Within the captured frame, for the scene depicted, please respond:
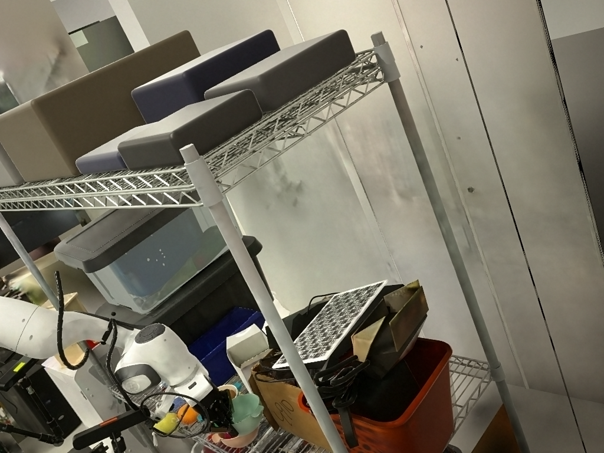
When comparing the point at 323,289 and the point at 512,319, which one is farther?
the point at 323,289

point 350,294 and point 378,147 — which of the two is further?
point 378,147

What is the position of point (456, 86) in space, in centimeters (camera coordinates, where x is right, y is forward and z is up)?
(48.6, 185.1, 43.9)

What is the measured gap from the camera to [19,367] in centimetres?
176.0

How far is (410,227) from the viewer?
2.325 metres

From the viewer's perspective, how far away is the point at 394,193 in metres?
2.279

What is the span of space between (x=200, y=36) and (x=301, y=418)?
1700mm

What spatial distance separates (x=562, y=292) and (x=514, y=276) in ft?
0.558

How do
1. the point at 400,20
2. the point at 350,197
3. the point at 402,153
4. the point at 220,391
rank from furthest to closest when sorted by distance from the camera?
the point at 350,197 > the point at 402,153 > the point at 400,20 > the point at 220,391

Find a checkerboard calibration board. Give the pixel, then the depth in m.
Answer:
(339, 306), 1.484 m

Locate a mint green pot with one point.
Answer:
[248,405]

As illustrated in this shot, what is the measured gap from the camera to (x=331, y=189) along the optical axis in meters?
2.504

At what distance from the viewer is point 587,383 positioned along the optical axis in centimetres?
217.9

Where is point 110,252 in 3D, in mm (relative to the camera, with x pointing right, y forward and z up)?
(-571, 1761, -77)

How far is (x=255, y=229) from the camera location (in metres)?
3.059

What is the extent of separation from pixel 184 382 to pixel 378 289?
0.500 m

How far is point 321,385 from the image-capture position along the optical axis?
3.998 feet

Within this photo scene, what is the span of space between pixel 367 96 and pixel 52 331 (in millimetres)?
1320

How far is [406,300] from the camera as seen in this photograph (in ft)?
4.418
